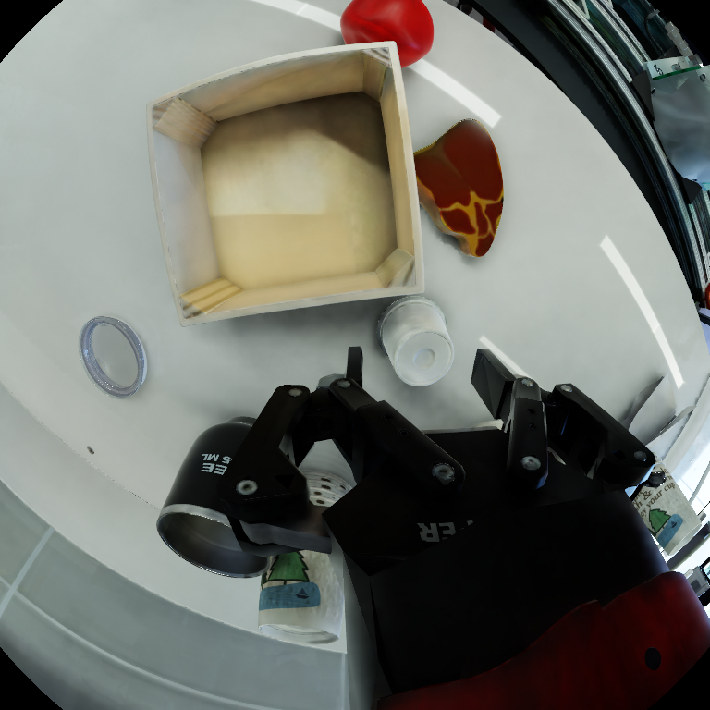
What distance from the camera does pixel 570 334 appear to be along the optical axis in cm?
22.5

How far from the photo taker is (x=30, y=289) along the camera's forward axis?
8.02 inches

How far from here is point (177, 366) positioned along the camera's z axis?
238 millimetres

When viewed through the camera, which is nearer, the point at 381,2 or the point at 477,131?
the point at 381,2

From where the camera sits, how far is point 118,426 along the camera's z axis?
0.878ft

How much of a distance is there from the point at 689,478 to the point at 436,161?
740 millimetres

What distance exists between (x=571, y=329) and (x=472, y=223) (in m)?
0.131

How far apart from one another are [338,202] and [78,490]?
434 millimetres

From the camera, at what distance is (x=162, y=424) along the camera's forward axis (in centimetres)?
26.4

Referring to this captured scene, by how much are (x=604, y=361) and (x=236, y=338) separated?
0.327 metres

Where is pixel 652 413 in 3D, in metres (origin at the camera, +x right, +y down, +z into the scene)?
(0.334, 0.066, 0.240)

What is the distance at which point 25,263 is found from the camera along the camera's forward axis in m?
0.192

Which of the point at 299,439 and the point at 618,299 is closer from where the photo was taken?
the point at 299,439

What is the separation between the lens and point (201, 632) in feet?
0.759

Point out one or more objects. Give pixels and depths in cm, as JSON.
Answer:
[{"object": "clear tumbler lid", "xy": [124, 377], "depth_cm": 23.3}, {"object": "toy meat slice", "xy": [443, 172], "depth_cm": 16.9}, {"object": "cream open box", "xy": [252, 194], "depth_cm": 18.2}, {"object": "white folded paper napkin", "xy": [650, 407], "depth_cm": 23.7}]

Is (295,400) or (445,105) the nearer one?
(295,400)

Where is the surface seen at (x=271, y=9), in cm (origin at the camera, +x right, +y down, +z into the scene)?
(-6.0, -25.0, 12.4)

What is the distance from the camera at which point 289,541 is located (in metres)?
0.073
